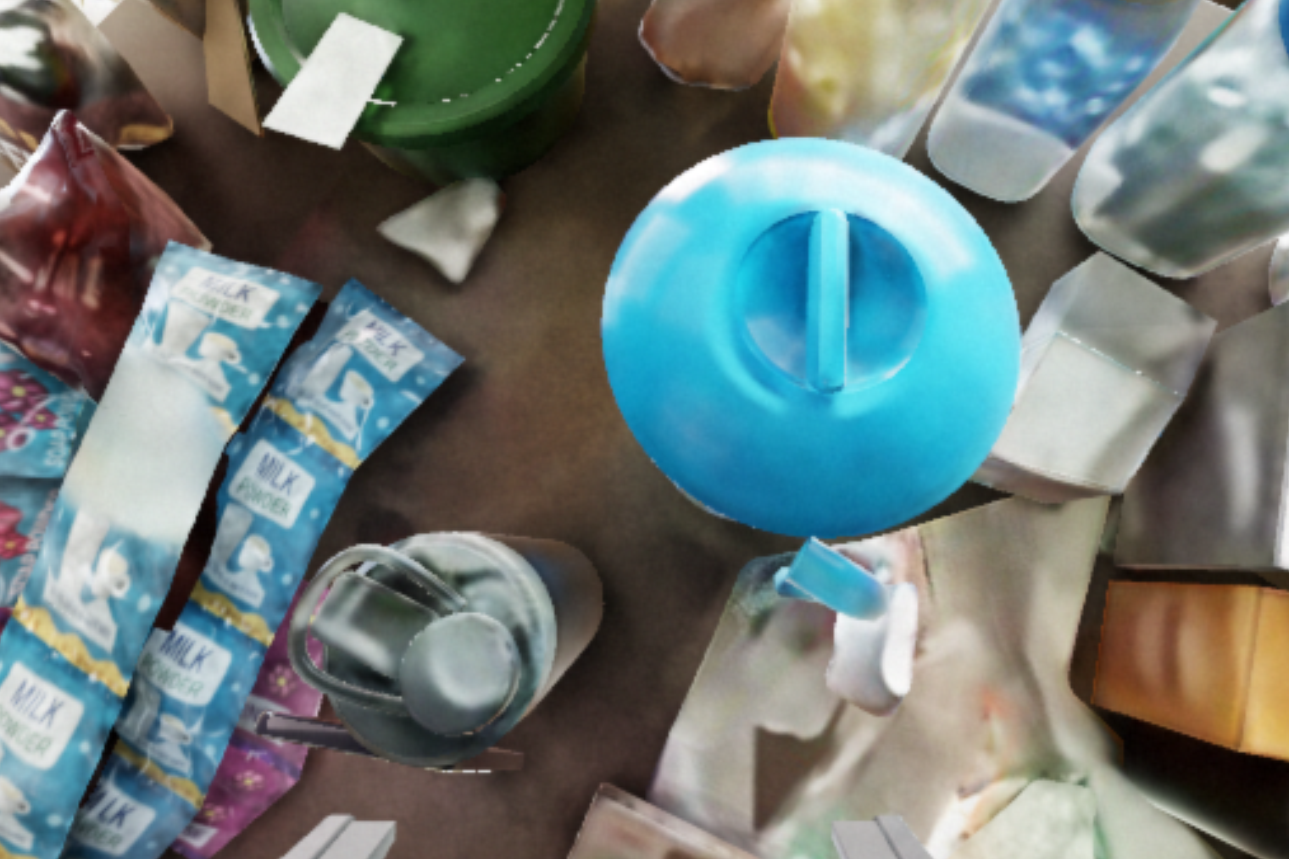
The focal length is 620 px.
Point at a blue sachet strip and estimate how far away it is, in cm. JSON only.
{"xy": [1, 786], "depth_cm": 29.6}
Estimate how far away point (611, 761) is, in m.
0.348
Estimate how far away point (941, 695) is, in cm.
35.1
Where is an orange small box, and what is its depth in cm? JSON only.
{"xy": [1226, 651], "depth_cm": 27.8}
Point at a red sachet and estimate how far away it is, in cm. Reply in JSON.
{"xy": [87, 237], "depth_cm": 30.5}
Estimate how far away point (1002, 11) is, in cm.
31.4
